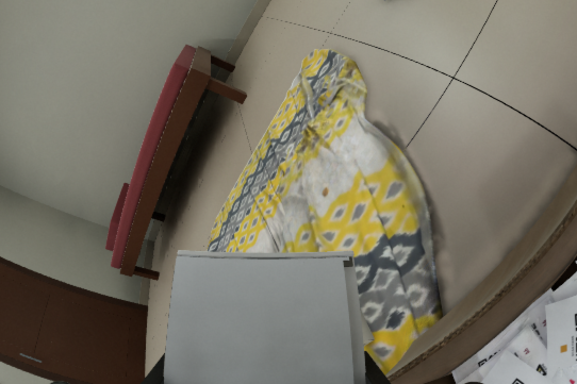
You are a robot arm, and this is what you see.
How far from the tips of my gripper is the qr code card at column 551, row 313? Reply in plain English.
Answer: Measured at the fingertips, my distance to the qr code card at column 551, row 313 is 29.2 cm.
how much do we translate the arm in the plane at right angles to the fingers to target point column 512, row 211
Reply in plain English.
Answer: The end effector points straight at point column 512, row 211 after shifting 32.3 cm to the right and 5.7 cm up.
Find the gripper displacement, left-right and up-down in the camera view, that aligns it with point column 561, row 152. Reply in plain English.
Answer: To aim the arm at point column 561, row 152, jog it 37.7 cm to the right and 12.6 cm up.
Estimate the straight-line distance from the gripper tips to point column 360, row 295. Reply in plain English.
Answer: From the end effector fingertips to point column 360, row 295 it is 40.9 cm.
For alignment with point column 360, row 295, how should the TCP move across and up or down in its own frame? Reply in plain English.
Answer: The in-plane displacement from the gripper axis to point column 360, row 295 amounts to 16.6 cm to the right and 8.8 cm down.
